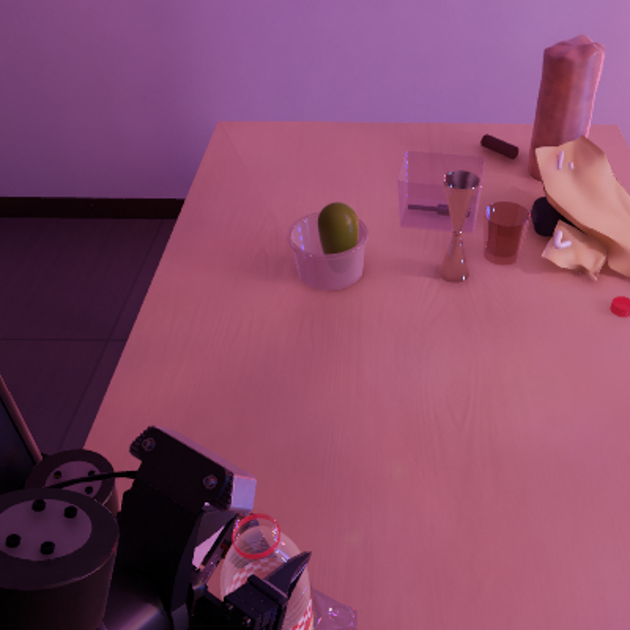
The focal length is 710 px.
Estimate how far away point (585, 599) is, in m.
0.669
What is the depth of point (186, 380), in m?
0.873
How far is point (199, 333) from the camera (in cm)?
93.7
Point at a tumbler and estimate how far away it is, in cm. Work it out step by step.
Location: (501, 249)
Endpoints: (505, 264), (507, 201)
Size in the image = √((507 − 505)² + (264 − 201)²) = 63 px
True size ≈ 9.5 cm
Depth = focal length × true size / size in the image = 710 × 9.5 / 63 = 107.1 cm
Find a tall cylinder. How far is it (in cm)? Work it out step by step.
Location: (578, 66)
Endpoints: (537, 104), (592, 112)
Size in the image = √((592 − 537)² + (112 − 104)²) = 56 px
True size ≈ 9.0 cm
Depth = focal length × true size / size in the image = 710 × 9.0 / 56 = 114.1 cm
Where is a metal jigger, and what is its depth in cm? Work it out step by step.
Location: (459, 180)
Endpoints: (457, 283), (461, 170)
Size in the image = √((461 − 457)² + (283 − 170)²) = 113 px
True size ≈ 16.4 cm
Depth = focal length × true size / size in the image = 710 × 16.4 / 113 = 103.0 cm
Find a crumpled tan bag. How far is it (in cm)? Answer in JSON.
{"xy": [569, 166], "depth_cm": 110.4}
